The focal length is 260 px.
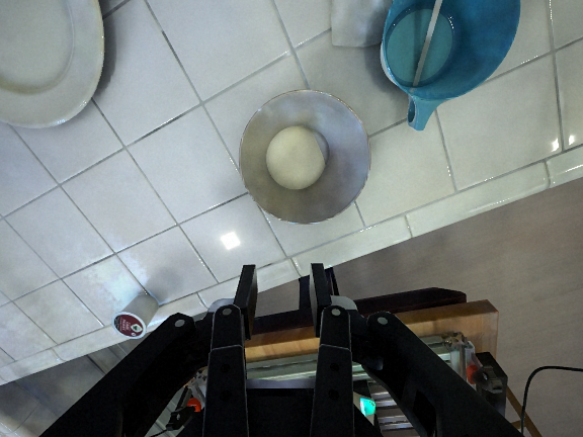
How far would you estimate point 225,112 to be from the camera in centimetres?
29.1

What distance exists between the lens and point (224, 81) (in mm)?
279

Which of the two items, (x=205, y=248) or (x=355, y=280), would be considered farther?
(x=355, y=280)

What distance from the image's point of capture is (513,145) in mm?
290

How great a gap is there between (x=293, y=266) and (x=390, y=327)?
0.260 meters

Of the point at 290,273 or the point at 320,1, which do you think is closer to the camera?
the point at 320,1

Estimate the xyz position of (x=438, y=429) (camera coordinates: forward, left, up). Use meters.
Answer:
(0.079, -0.043, -0.063)

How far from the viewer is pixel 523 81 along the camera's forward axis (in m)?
0.266

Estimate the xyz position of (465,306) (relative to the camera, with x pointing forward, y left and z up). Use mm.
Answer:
(457, -298, -151)

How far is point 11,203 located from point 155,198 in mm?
204

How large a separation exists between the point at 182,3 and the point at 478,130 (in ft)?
1.081

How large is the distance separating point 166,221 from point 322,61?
0.269 metres

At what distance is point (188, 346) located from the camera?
0.348 ft

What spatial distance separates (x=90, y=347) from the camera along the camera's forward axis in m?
0.448

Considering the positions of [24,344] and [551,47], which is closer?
[551,47]

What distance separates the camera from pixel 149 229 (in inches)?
13.92

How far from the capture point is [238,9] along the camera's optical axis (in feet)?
0.832

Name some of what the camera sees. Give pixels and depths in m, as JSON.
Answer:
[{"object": "thin stick", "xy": [436, 7], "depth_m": 0.208}, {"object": "bowl", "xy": [318, 201], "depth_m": 0.291}]
